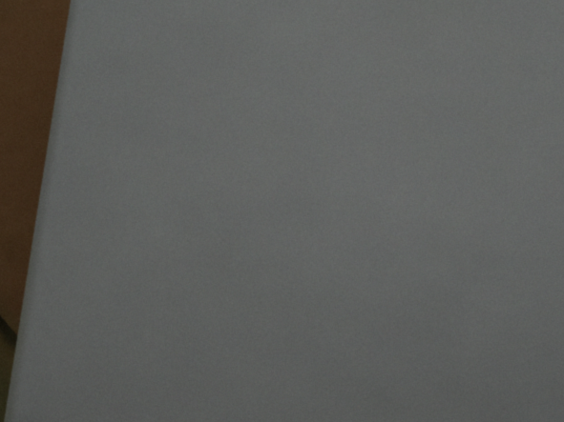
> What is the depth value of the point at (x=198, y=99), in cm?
8.2
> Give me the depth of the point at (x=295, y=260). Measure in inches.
3.0
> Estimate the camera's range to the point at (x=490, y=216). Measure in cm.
7.6
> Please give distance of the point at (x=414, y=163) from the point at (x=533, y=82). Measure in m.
0.013
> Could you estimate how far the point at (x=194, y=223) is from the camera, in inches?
3.0
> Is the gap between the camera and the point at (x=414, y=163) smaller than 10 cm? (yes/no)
Yes
